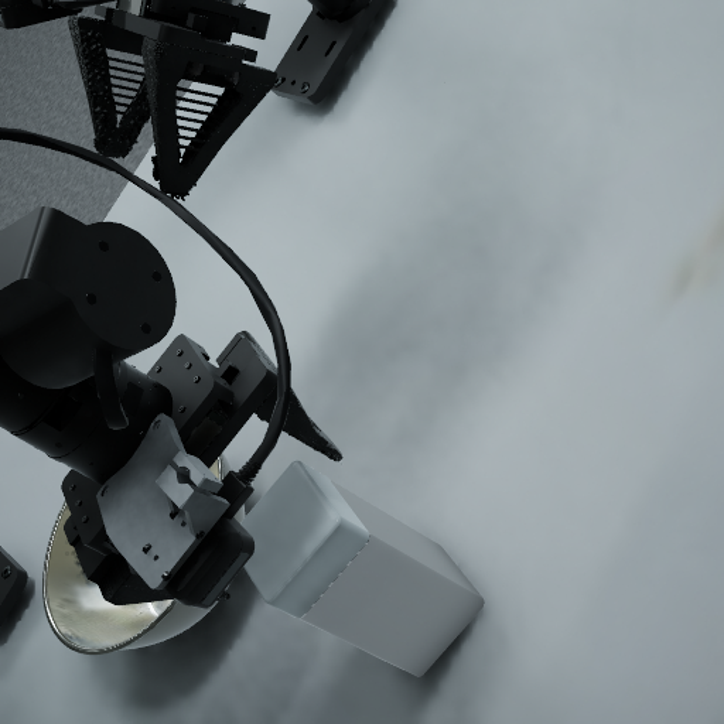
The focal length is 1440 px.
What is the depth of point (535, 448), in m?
0.826
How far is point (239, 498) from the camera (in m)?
0.645
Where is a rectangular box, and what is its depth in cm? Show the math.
Location: (292, 550)
Edges: (255, 587), (338, 492)
Size in the image = √((338 − 255)² + (587 − 492)²) = 126 px
Real size ≈ 6.5 cm
Depth = focal length × real size / size in the image = 1440 × 6.5 / 126 = 74.3 cm
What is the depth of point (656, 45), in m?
0.912
